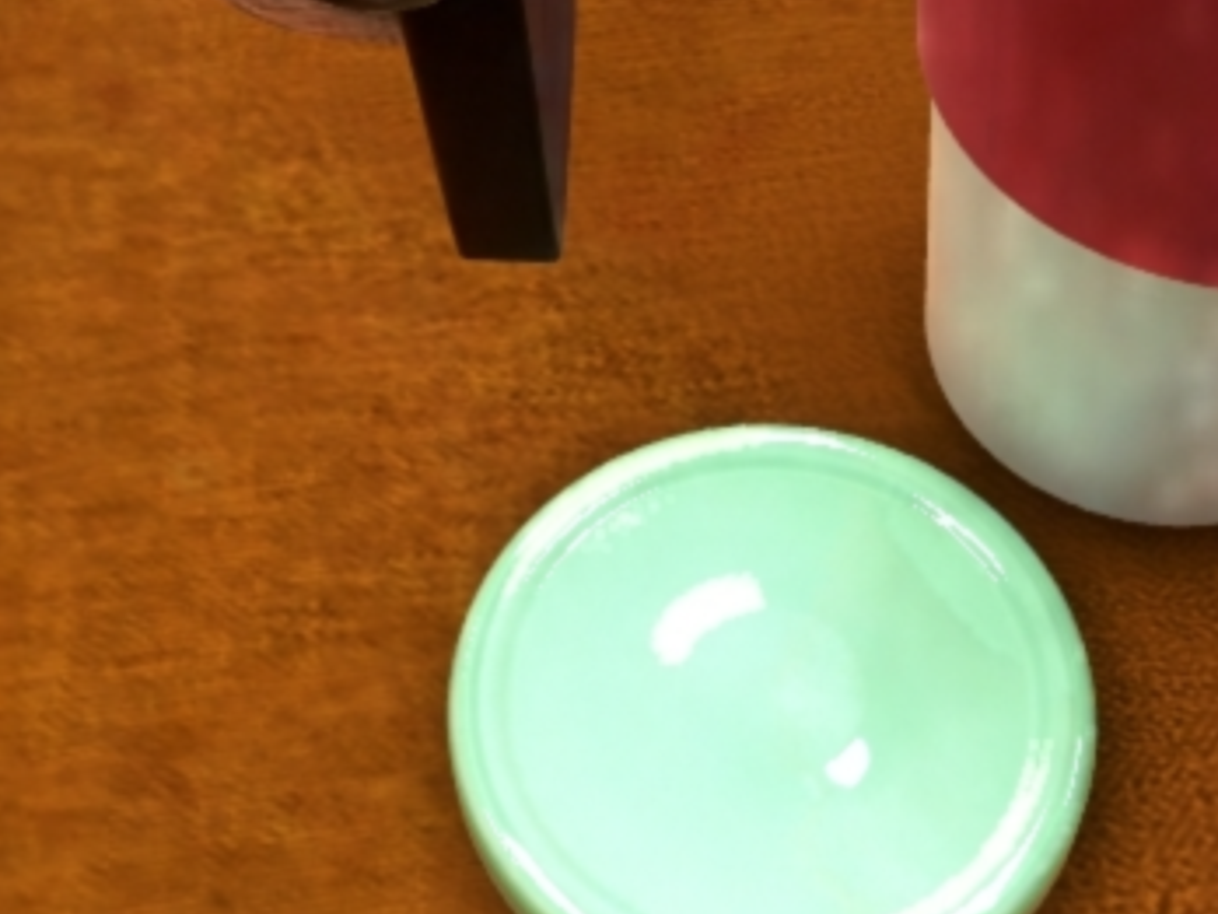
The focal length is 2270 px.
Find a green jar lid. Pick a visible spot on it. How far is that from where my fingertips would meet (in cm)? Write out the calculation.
Where the fingertips would meet: pixel (1148, 230), depth: about 17.1 cm
Green jar lid: pixel (789, 821), depth: about 28.7 cm
Ahead = object depth - fingertip depth = 28.7 - 17.1 = 11.6 cm
Right of the fingertips: about -1.9 cm
Down from the fingertips: about 6.4 cm
Distance = sqrt(ahead^2 + right^2 + down^2) = sqrt(11.6^2 + (-1.9)^2 + 6.4^2) = 13.4 cm
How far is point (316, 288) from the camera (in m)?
0.35
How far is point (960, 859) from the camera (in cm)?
28.4
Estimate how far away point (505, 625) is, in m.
0.30
